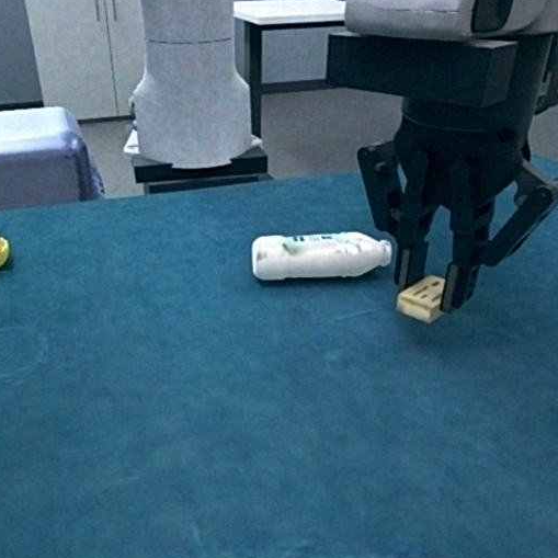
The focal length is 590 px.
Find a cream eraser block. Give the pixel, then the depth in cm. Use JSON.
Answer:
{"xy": [420, 304], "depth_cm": 40.8}

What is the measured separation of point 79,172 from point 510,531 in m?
0.72

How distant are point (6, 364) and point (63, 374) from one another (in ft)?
0.15

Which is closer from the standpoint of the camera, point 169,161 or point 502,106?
point 502,106

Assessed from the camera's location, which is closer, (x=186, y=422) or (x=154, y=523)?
(x=154, y=523)

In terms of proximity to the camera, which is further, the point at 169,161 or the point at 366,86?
the point at 169,161

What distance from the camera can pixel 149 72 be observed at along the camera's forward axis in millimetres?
719

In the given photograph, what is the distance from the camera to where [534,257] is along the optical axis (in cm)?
57.0

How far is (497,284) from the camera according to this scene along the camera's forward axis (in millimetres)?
522

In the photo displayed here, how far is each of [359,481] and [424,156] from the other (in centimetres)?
19.9

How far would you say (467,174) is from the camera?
0.36 m

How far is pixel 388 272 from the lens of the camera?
1.761ft

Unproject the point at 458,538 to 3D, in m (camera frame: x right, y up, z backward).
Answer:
(0.089, -0.129, -0.289)

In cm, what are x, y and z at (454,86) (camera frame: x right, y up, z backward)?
(8.0, 8.8, -28.7)

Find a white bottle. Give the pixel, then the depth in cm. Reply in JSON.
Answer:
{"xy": [363, 254], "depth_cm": 50.6}

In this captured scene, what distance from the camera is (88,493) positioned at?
302mm

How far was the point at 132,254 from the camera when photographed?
21.88 inches

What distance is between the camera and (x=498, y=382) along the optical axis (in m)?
0.40

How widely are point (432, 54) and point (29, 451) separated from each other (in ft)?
0.99
